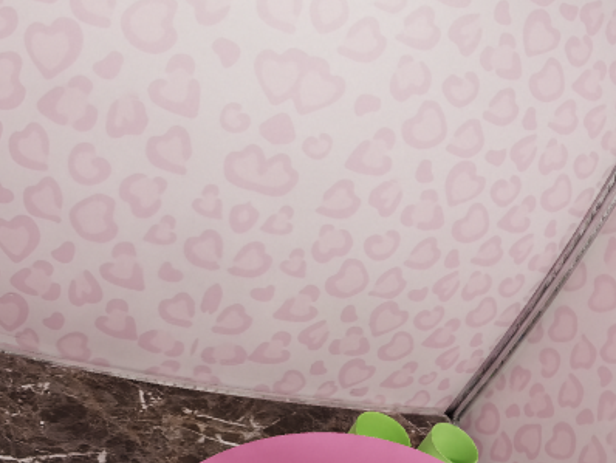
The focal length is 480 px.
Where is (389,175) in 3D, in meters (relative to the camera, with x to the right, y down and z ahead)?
(0.116, -0.081, 0.686)

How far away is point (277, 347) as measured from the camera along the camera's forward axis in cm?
78.7

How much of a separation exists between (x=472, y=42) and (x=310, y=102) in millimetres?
248

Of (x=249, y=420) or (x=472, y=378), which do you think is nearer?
(x=249, y=420)

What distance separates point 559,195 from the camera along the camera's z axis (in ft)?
2.537

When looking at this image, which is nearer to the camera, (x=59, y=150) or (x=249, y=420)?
(x=59, y=150)

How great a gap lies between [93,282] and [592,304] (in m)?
0.846

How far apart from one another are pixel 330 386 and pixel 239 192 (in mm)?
426

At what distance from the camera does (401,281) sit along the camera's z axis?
0.781 meters

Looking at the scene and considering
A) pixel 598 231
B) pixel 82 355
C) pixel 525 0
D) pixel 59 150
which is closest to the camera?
pixel 59 150

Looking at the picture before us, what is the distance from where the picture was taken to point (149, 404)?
2.184 ft

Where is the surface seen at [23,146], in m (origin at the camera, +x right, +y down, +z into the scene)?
(-0.355, -0.114, 0.531)

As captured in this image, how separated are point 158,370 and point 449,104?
614 mm

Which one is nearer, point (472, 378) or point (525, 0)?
point (525, 0)

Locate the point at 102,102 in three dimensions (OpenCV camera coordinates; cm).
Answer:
(-24.7, -16.0, 53.9)

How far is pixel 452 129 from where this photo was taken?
0.674 metres

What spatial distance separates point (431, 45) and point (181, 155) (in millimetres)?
360

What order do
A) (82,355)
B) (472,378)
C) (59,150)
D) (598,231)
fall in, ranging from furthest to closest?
(472,378) → (598,231) → (82,355) → (59,150)

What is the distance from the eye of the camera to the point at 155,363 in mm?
739

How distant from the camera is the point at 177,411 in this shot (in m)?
0.679

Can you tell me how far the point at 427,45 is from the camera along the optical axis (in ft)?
1.994

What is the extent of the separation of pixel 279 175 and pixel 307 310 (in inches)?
9.29

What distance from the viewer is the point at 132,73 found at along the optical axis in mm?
534
